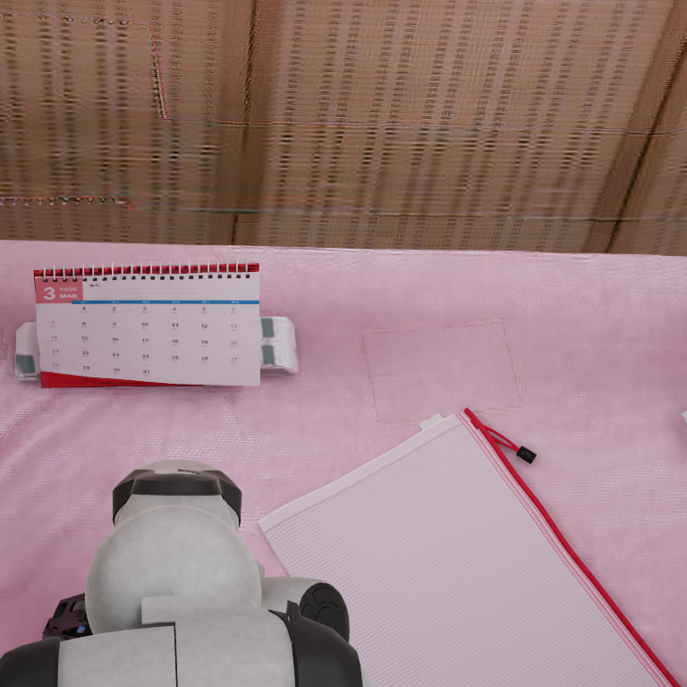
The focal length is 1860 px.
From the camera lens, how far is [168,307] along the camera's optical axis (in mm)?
1723

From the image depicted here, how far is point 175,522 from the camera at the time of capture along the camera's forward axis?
1.081 metres

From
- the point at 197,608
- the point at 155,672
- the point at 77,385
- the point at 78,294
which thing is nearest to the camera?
the point at 155,672

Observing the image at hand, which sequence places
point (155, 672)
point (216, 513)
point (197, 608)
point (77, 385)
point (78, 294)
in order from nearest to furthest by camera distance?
point (155, 672) < point (197, 608) < point (216, 513) < point (78, 294) < point (77, 385)

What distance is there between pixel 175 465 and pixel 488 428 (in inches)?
19.47

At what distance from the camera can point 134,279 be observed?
5.564ft

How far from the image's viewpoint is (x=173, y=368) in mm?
1776

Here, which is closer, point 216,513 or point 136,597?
point 136,597

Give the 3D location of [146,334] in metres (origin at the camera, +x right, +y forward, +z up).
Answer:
(-0.185, 1.746, 0.009)

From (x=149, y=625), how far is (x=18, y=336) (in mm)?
822

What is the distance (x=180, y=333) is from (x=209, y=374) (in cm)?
5.9

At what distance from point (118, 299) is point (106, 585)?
0.667m

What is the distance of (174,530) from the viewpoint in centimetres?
107.7

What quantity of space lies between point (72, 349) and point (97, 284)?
94 mm

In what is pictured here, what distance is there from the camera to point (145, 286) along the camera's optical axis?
1703 mm

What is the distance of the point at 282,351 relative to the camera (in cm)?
183.3

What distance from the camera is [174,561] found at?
3.497 feet

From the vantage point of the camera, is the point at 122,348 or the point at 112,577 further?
the point at 122,348

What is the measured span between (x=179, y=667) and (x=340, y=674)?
8.7 cm

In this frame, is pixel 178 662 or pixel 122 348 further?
pixel 122 348

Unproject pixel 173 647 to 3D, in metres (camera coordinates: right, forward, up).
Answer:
(-0.092, 1.006, -0.164)

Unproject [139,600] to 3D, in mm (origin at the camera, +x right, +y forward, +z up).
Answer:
(-116, 1063, -147)

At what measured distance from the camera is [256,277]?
5.609 ft
